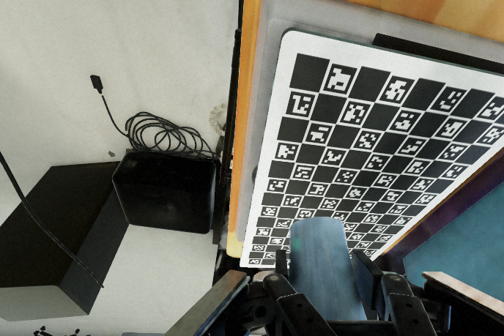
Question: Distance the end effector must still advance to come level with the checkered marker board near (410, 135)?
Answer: Roughly 34 mm

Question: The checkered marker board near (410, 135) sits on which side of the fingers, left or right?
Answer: Right

